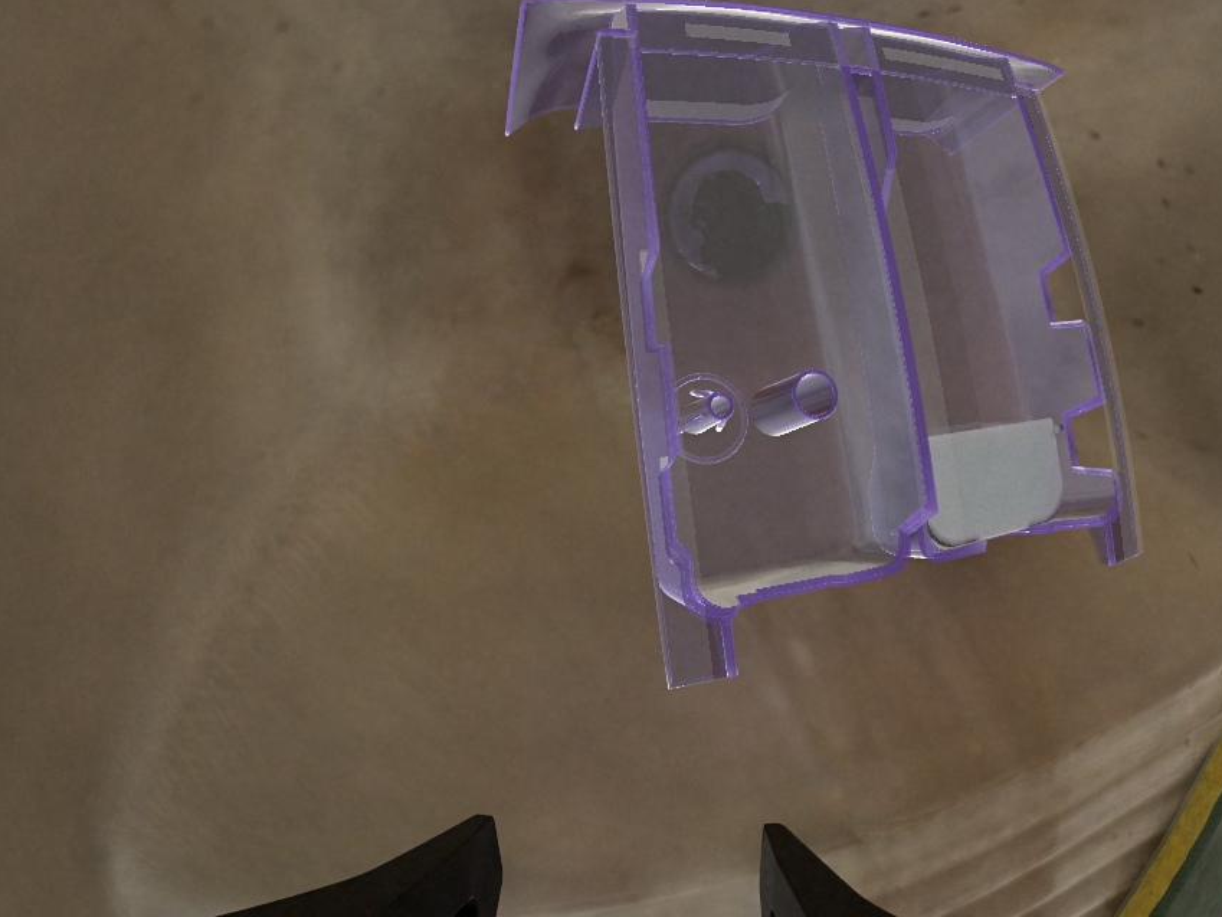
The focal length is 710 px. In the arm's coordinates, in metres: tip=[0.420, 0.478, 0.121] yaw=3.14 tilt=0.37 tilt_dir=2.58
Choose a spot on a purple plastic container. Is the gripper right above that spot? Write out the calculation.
Purple plastic container: pixel (765, 279)
Spot straight below the gripper: (508, 444)
Error right in the picture ~ 0.093 m
Error up in the picture ~ 0.067 m
Picture right, in the arm's axes = (cos(yaw), sin(yaw)) = (cos(3.14), sin(3.14)) = (-1.000, 0.002)
Picture up, in the arm's axes = (-sin(yaw), cos(yaw)) = (-0.002, -1.000)
Move = error right * picture right + error up * picture up = 0.093 * (-1.000, 0.002) + 0.067 * (-0.002, -1.000) = (-0.093, -0.067) m
New position = tip + move = (0.420, 0.478) + (-0.093, -0.067) = (0.327, 0.411) m
Distance to move = sqrt((-0.093)**2 + (-0.067)**2) = 0.115 m
Lined up (within 0.02 m)? 0.115 >= 0.02, so no
